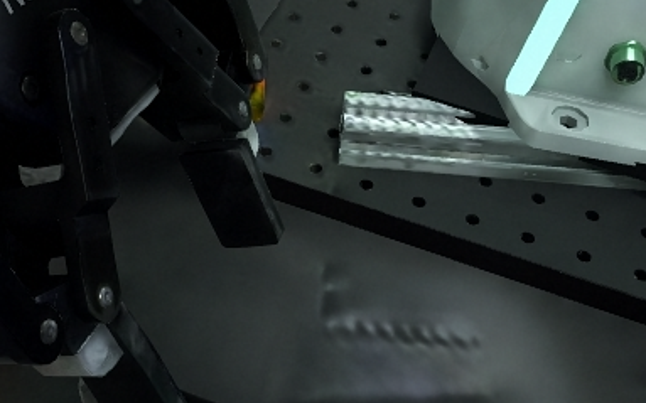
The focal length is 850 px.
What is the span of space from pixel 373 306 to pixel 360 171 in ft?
0.220

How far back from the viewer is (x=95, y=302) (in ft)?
0.604

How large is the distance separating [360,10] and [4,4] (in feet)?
1.064

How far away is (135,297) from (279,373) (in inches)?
2.79

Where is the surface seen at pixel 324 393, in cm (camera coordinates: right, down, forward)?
(0.1, 7.7, 33.7)

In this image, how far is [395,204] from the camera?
1.265ft

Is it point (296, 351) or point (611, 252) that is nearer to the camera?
point (296, 351)

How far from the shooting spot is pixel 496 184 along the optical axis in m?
0.400

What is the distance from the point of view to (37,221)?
0.612ft

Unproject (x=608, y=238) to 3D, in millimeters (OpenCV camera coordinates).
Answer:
(128, 17, 384)

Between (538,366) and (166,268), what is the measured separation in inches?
6.49

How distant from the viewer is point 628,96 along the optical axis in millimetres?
385

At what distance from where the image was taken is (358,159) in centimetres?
39.4

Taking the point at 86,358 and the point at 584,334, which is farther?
the point at 584,334

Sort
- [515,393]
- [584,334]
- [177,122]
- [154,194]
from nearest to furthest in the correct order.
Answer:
[177,122] < [515,393] < [584,334] < [154,194]

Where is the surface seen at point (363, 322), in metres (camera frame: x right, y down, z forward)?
(0.017, 0.052, 0.361)

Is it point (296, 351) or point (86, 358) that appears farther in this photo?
point (296, 351)

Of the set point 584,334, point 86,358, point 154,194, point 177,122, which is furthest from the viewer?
point 154,194

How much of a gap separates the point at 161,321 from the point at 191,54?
0.533 ft

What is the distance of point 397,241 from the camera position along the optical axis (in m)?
0.392

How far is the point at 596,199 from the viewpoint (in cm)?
39.9

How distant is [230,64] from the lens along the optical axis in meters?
0.256

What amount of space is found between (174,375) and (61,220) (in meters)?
0.167
